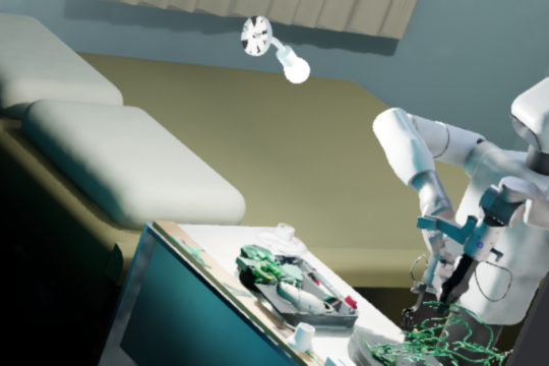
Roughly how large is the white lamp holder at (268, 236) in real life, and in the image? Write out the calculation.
True size ≈ 12.5 cm
Edges: (264, 228), (306, 250)
Apparent size = √((306 − 264)² + (250 − 228)²) = 47 px
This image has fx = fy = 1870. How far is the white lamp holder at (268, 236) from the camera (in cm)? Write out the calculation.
Distance = focal length × true size / apparent size = 1870 × 12.5 / 47 = 497.3 cm
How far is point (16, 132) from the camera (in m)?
5.190
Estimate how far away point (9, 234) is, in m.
5.147
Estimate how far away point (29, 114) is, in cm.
512.0
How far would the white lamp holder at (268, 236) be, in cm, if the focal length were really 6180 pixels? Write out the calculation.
Distance = focal length × true size / apparent size = 6180 × 12.5 / 47 = 1643.6 cm
